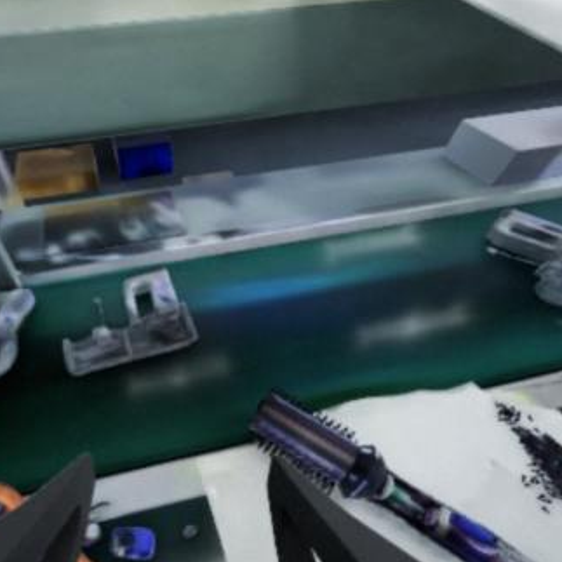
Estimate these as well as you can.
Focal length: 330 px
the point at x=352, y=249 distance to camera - 87.9 centimetres
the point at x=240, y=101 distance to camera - 16.6 centimetres
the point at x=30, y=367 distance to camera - 44.7 centimetres
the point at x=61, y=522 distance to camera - 5.7 centimetres
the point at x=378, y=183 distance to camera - 105.3 centimetres
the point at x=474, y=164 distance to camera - 115.3 centimetres
